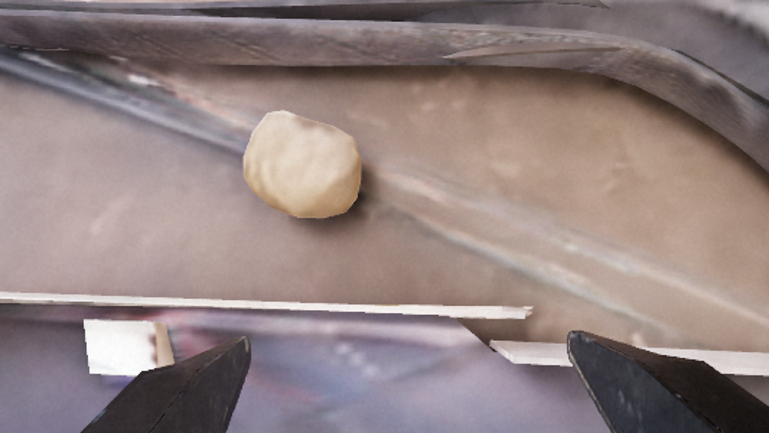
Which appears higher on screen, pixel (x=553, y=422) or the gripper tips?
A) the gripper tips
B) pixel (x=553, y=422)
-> A)
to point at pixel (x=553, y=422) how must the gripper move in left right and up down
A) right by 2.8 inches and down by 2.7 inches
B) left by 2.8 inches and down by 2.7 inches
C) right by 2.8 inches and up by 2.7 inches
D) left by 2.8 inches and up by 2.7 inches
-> A)
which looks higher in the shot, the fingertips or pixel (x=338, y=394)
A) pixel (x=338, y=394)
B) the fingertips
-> B)
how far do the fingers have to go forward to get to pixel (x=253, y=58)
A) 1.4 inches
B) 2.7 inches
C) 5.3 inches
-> C)
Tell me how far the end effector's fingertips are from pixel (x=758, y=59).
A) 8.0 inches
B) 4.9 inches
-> A)
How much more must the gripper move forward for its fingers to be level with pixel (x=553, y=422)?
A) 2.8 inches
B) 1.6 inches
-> A)
